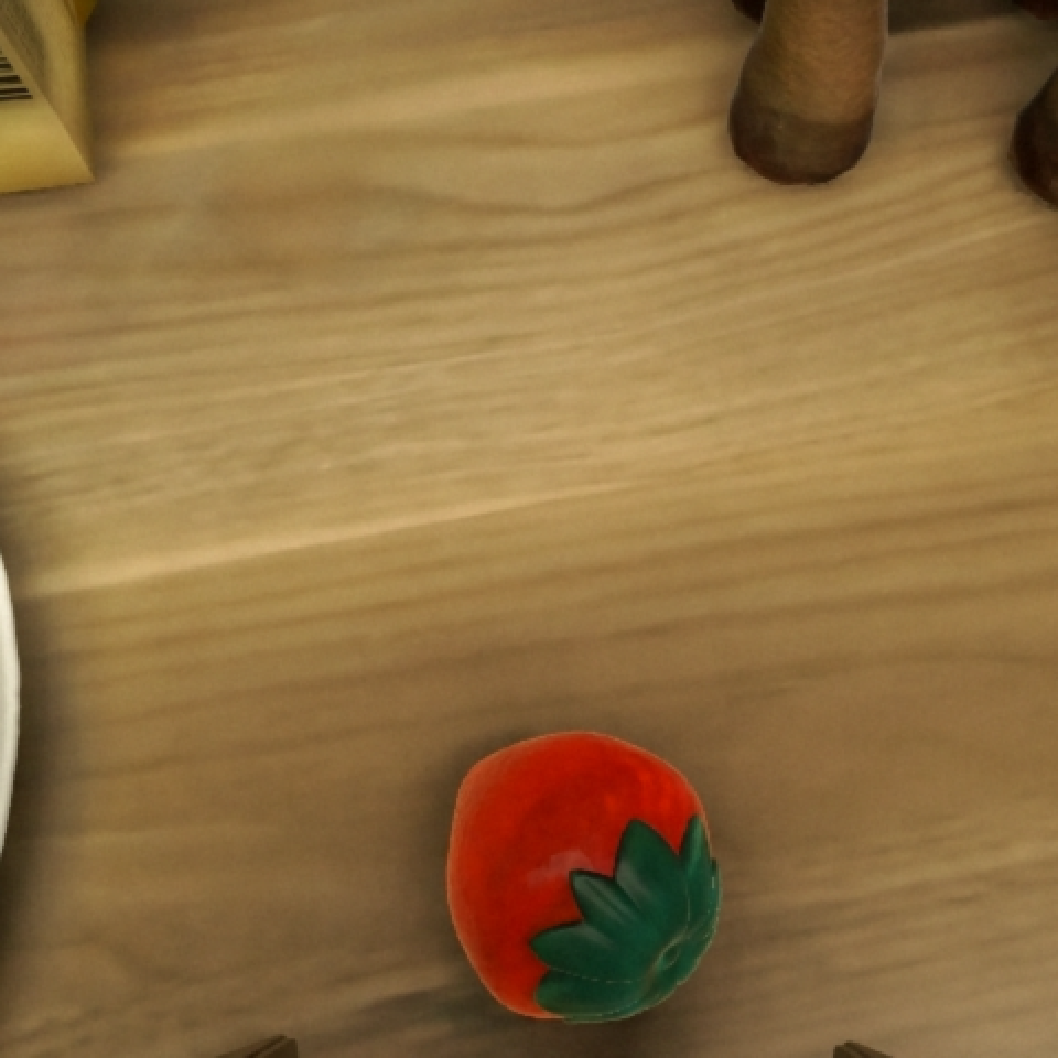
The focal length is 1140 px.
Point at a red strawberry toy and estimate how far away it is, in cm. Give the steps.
Pixel: (618, 836)
Edges: (584, 731), (584, 1022)
Apparent size = 1022 - 731 = 291 px
Physical size ~ 4.2 cm
Depth = focal length * physical size / apparent size = 1140 * 4.2 / 291 = 16.5 cm
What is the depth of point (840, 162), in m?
0.258
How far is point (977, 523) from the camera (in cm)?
23.4
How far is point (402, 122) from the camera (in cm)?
27.0
